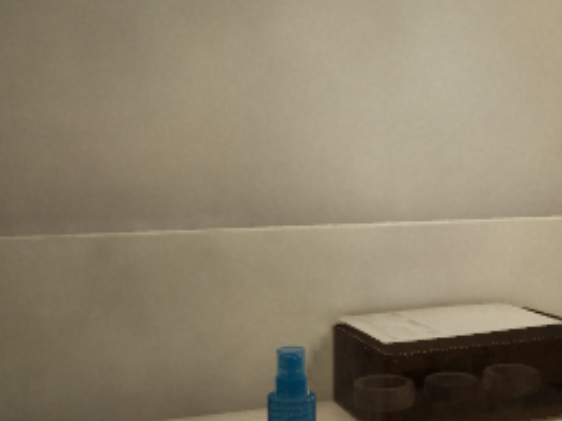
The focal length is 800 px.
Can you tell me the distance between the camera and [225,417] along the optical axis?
66.4 centimetres

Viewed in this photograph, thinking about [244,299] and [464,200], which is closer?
[244,299]

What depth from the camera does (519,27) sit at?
0.753 meters

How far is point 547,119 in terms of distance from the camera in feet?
2.518

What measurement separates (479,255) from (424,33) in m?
0.212

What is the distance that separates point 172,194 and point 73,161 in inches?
3.18

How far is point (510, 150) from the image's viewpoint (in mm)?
758

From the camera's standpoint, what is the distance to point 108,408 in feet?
2.133

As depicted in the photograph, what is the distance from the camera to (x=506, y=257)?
743 millimetres

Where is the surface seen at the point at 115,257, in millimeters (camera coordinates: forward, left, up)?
(645, 129, -37)

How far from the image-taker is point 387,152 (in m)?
0.723

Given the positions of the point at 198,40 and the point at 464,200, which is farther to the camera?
the point at 464,200

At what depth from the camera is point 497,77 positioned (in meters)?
0.750

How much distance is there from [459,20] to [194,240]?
1.048 ft

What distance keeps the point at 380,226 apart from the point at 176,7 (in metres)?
0.253

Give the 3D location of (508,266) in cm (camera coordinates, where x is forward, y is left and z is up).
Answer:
(74.4, -21.7, -5.3)
